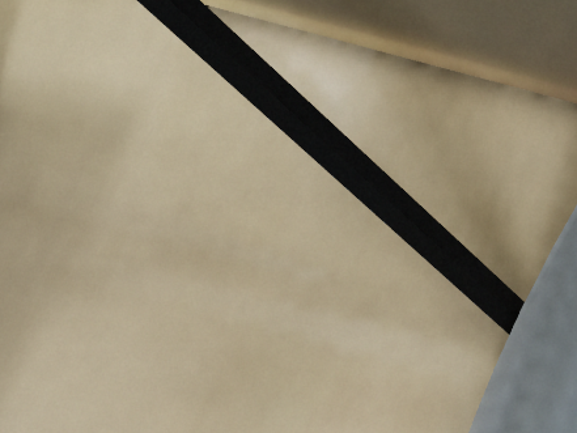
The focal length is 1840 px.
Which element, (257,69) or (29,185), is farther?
(29,185)

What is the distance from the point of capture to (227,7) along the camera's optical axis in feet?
1.534

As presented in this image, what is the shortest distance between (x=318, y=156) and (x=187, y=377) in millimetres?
82

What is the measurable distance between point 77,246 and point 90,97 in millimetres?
41

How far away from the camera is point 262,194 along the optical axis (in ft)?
1.481

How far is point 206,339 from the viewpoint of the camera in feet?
1.432

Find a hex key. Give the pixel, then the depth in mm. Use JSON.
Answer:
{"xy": [437, 245], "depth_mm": 398}

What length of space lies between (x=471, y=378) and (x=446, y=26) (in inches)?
3.34

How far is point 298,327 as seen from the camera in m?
0.437

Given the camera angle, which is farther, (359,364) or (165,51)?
(165,51)

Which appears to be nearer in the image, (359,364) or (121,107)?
(359,364)

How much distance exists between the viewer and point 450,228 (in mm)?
447

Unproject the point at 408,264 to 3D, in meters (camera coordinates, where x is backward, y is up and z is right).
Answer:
(-0.443, -0.012, 0.029)

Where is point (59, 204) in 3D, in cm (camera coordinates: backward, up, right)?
(-45.1, 0.3, -5.6)

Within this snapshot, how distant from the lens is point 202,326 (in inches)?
17.23

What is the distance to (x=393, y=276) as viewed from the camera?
1.451 ft

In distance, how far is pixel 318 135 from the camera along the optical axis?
371mm

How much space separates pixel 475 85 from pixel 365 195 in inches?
3.49
